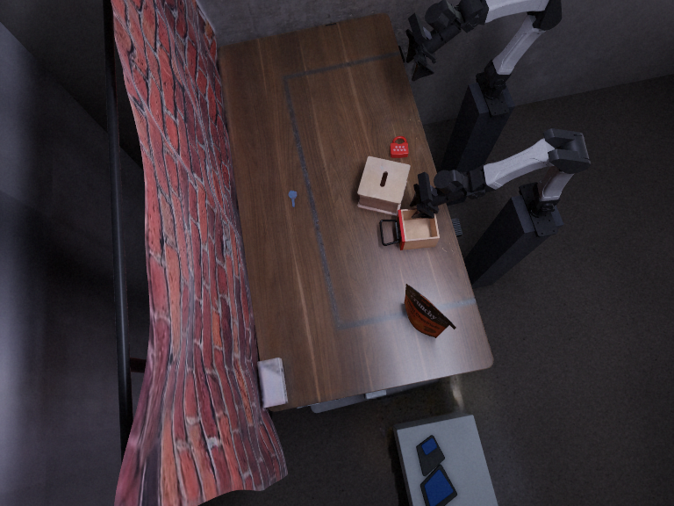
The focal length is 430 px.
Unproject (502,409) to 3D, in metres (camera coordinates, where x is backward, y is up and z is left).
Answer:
(-2.093, -0.771, -0.815)

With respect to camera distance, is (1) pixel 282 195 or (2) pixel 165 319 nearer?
(2) pixel 165 319

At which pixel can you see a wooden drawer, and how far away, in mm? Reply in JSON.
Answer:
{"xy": [410, 236], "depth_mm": 1481}

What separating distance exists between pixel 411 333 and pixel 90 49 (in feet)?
5.452

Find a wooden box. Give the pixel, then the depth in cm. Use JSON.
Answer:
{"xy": [384, 192], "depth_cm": 142.0}

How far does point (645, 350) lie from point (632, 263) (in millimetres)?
462

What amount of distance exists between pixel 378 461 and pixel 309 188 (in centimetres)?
137.1

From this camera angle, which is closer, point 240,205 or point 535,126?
point 240,205

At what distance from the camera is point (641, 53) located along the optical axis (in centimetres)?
238.5

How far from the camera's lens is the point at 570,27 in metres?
2.096

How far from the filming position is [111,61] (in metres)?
0.818

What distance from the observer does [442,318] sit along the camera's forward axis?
3.894 feet

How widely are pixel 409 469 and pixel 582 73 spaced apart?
233.5 cm

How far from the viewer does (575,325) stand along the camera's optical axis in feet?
7.209

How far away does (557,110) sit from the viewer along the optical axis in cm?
259.9

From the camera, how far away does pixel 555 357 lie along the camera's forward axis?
2154mm

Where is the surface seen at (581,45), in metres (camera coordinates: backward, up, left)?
(-2.229, 1.089, -1.282)

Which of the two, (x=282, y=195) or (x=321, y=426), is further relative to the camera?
(x=321, y=426)

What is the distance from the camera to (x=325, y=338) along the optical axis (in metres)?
1.392
